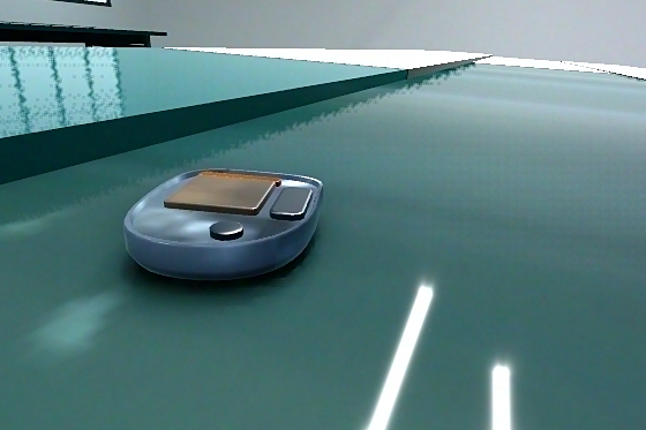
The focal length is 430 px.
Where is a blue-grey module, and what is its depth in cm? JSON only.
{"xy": [245, 206], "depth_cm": 8.3}
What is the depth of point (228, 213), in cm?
8.3
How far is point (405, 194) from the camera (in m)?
0.125
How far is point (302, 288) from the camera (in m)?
0.074
